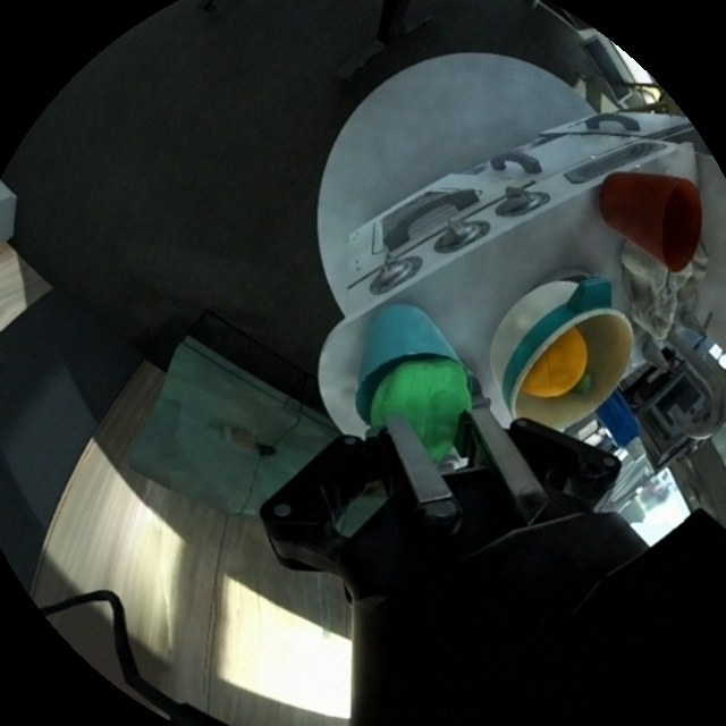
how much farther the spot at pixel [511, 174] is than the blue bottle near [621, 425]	0.064 metres
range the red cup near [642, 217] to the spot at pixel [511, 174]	0.240 metres
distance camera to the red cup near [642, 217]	0.107 metres
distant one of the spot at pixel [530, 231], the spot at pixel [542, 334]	The spot at pixel [530, 231]
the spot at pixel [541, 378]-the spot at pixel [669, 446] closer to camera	The spot at pixel [541, 378]
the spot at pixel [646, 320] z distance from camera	0.202 metres
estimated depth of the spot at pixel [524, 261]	0.200 metres
